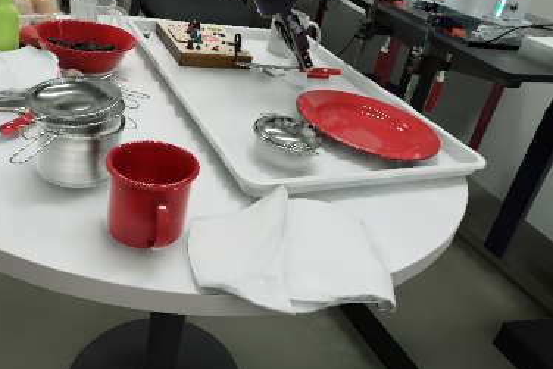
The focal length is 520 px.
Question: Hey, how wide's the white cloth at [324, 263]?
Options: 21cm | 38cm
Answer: 21cm

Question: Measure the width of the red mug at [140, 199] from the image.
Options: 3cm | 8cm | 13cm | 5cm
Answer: 8cm

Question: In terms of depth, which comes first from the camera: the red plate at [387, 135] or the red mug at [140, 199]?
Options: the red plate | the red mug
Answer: the red mug

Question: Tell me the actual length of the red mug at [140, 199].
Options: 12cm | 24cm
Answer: 12cm

